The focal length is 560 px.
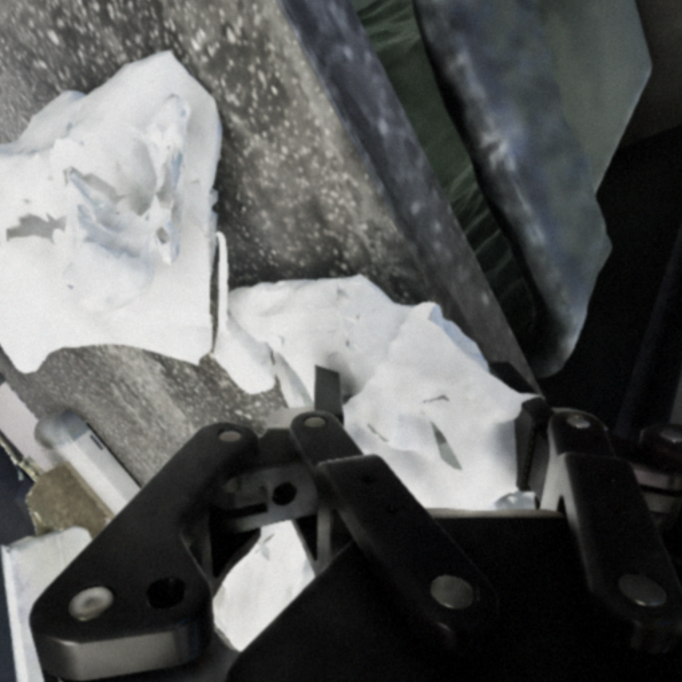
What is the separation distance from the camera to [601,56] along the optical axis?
63.6 cm

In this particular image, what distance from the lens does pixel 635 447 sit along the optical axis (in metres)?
0.128

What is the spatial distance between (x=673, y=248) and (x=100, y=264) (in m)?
0.550

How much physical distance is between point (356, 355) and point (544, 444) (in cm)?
5.1

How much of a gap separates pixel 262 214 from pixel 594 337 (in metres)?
0.365

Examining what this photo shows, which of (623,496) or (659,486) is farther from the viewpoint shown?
(659,486)

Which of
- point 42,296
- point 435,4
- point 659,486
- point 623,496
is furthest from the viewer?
point 435,4

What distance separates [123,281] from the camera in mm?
157

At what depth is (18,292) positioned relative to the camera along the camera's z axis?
213 millimetres

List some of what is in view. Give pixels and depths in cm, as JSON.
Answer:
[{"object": "white crumpled paper", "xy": [118, 238], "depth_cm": 16.4}]

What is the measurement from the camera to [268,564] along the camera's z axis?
283mm

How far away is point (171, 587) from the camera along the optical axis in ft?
0.256

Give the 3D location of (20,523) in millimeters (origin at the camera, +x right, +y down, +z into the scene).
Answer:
(-374, 213, 629)

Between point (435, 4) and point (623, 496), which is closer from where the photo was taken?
point (623, 496)

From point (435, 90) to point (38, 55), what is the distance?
2.729 ft

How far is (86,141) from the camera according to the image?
7.12 inches

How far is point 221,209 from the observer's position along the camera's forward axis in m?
0.220

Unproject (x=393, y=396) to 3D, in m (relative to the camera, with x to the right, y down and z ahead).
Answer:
(0.014, 0.015, 0.147)
